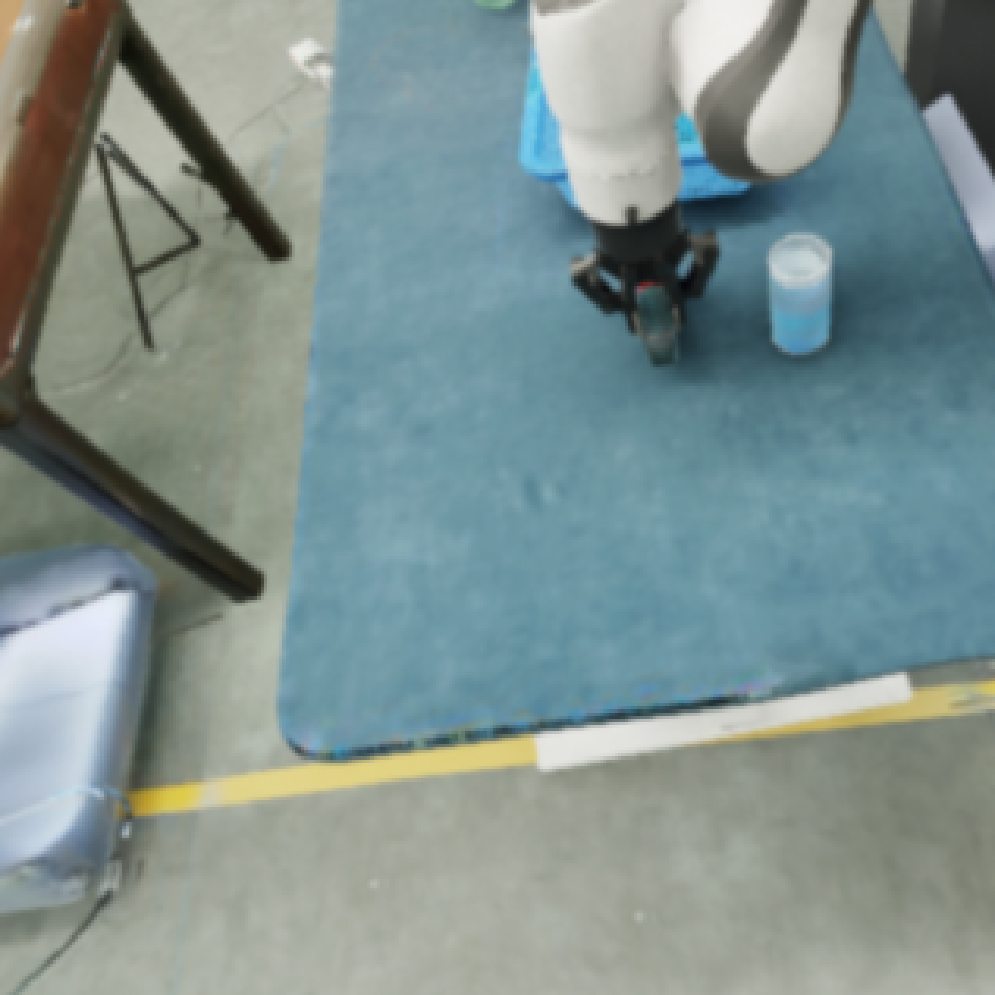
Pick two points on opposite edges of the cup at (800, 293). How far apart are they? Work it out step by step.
Actual span ~ 10.9 cm
Edges: (800, 235), (800, 353)
Span in pixels = 353 - 235 = 118 px
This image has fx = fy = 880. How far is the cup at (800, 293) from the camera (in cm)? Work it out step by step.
Distance = focal length * actual span / span in pixels = 880 * 10.9 / 118 = 81.3 cm
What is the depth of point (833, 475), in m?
0.784
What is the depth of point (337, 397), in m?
0.932
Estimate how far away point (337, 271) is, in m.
1.023
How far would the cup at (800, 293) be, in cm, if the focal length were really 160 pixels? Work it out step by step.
Distance = focal length * actual span / span in pixels = 160 * 10.9 / 118 = 14.8 cm
